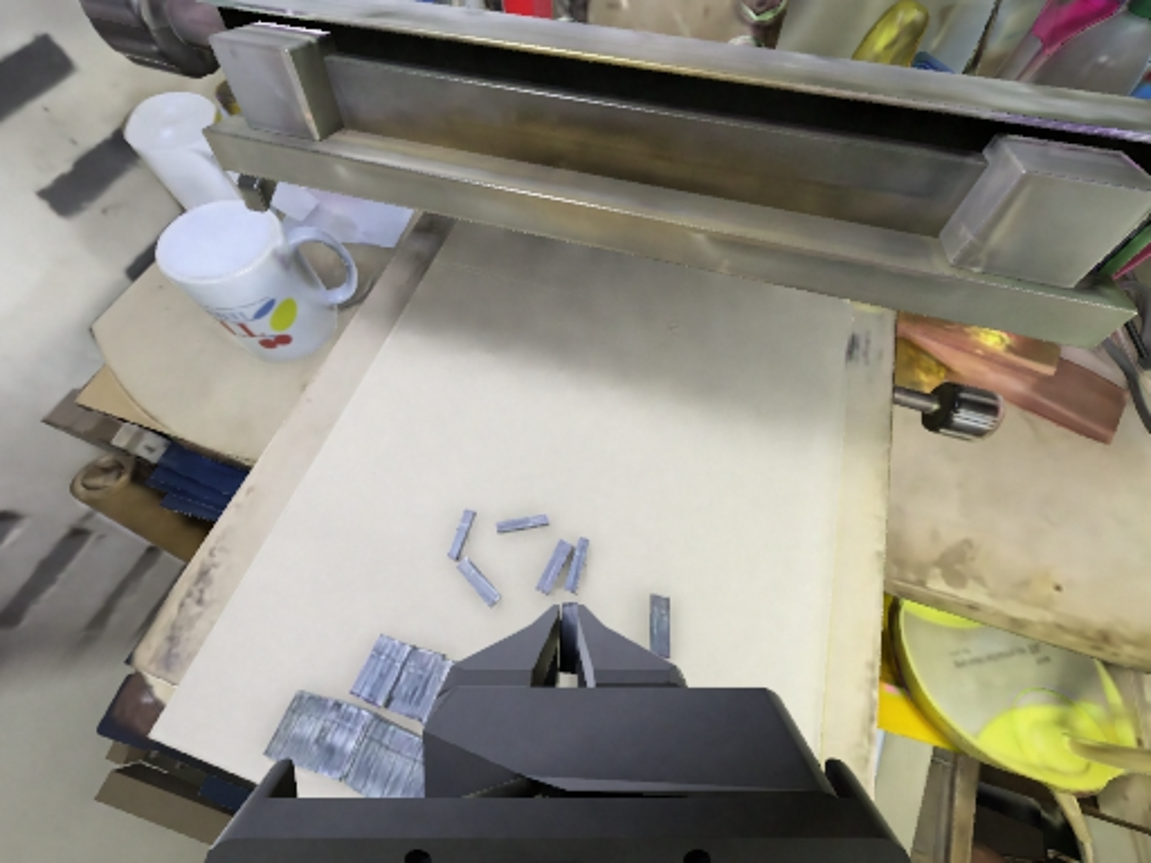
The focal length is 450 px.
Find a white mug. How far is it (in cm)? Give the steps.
Position in the image: (243, 291)
Opposite edges: (213, 321), (299, 226)
Size in the image = sqrt((299 - 213)^2 + (321 - 226)^2) = 128 px
Physical size ≈ 9.8 cm
Distance = focal length * physical size / size in the image = 450 * 9.8 / 128 = 34.5 cm
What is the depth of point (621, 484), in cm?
22.2
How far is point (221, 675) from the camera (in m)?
0.188
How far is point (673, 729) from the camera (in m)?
0.083
